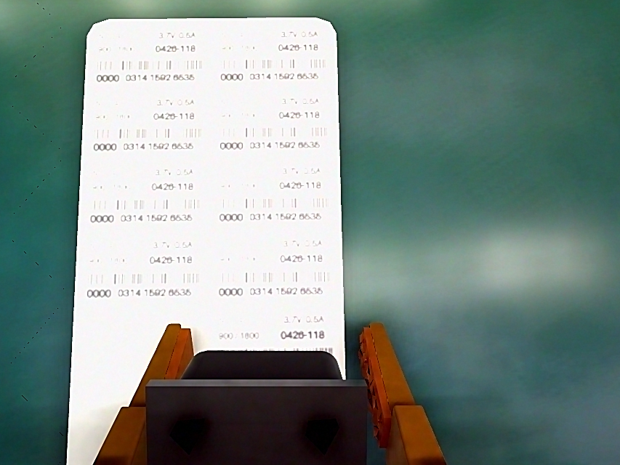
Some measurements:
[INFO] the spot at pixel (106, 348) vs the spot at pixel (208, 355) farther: the spot at pixel (106, 348)
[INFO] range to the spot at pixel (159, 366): 125 mm
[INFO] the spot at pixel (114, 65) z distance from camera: 168 mm
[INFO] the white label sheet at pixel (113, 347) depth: 155 mm
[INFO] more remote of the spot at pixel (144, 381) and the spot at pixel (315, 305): the spot at pixel (315, 305)
